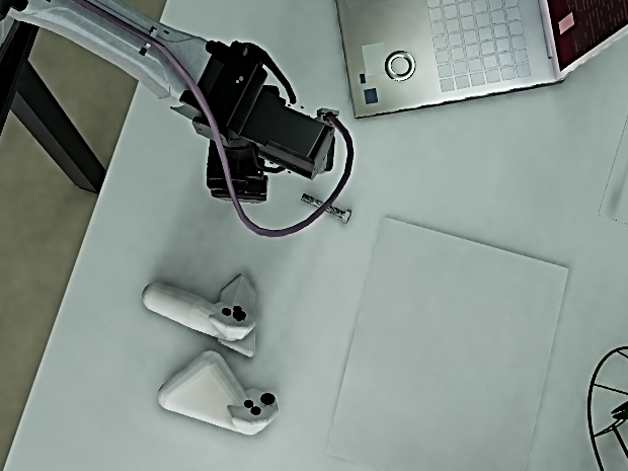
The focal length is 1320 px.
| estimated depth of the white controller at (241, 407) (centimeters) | 150 |
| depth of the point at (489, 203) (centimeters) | 158 |
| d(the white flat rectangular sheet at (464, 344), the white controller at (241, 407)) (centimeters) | 27 |
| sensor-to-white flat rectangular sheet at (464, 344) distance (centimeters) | 155 |
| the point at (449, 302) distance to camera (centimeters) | 156 |
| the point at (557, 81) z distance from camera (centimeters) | 159 |
